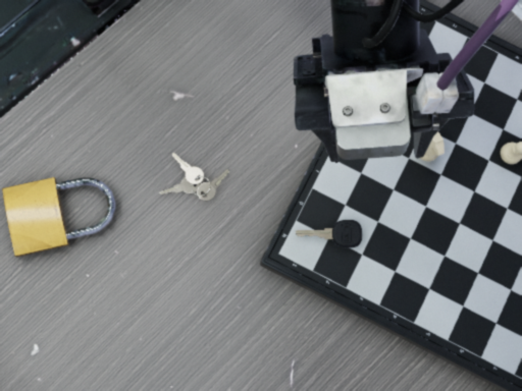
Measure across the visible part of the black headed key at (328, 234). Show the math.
Physical span ~ 6.2 cm
Endpoints: (296, 234), (361, 234)
Span in pixels = 361 - 296 = 65 px
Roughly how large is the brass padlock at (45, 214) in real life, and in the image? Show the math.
Physical span ~ 10.0 cm
Endpoints: (8, 223), (114, 199)
Span in pixels = sqrt((114 - 8)**2 + (223 - 199)**2) = 109 px
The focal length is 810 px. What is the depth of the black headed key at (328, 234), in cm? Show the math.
Depth = focal length * physical span / span in pixels = 810 * 6.2 / 65 = 77.3 cm
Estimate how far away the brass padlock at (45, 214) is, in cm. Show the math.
Depth = focal length * physical span / span in pixels = 810 * 10.0 / 109 = 74.3 cm
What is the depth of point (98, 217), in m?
0.78
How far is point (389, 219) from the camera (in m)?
0.78
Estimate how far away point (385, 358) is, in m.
0.77
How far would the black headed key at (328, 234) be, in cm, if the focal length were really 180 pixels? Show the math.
Depth = focal length * physical span / span in pixels = 180 * 6.2 / 65 = 17.2 cm
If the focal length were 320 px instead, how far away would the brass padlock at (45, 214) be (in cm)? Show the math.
Depth = focal length * physical span / span in pixels = 320 * 10.0 / 109 = 29.4 cm
